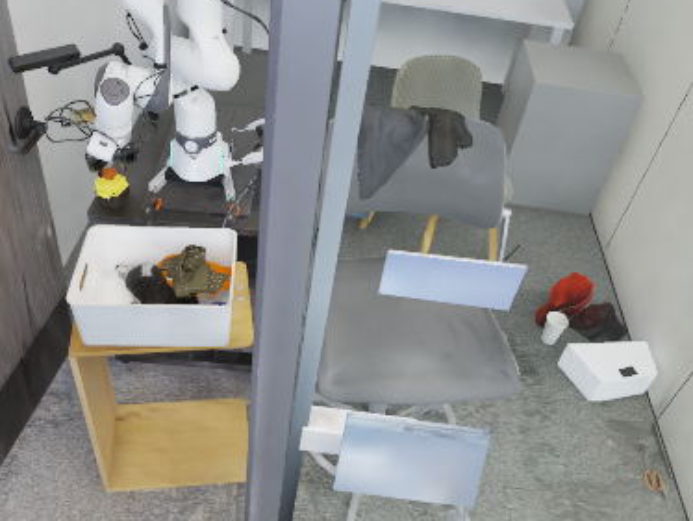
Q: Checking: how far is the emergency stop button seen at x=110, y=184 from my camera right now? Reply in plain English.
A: Around 6.2 feet.
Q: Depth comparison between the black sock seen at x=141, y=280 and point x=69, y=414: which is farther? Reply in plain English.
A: The farther one is point x=69, y=414.
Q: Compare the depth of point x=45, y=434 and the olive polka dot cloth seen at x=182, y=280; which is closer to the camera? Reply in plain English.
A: The nearer one is the olive polka dot cloth seen at x=182, y=280.
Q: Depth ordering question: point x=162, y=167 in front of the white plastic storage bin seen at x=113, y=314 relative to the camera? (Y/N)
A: N
